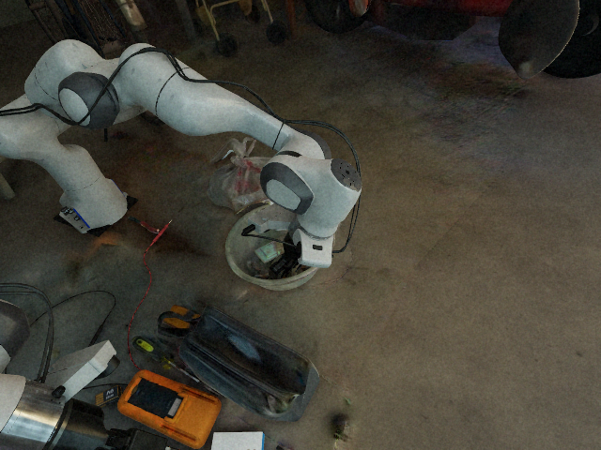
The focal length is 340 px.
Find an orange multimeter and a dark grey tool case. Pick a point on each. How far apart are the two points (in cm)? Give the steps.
Orange multimeter: pixel (180, 407), depth ~ 62.8 cm
Dark grey tool case: pixel (288, 382), depth ~ 57.9 cm
Gap across the image ~ 21.3 cm
Depth gap = 62.8 - 57.9 = 4.9 cm
Straight-line distance = sqrt(gap across the image**2 + depth gap**2) = sqrt(21.3**2 + 4.9**2) = 21.9 cm
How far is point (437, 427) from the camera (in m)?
0.610
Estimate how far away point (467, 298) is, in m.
0.777
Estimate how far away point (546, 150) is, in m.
1.111
